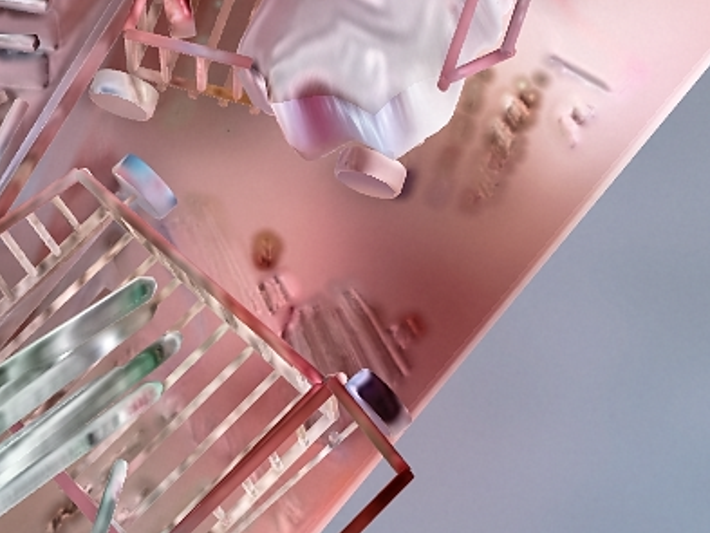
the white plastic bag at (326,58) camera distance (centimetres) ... 64.6
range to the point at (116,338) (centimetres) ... 61.9
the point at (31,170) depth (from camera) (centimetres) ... 70.3
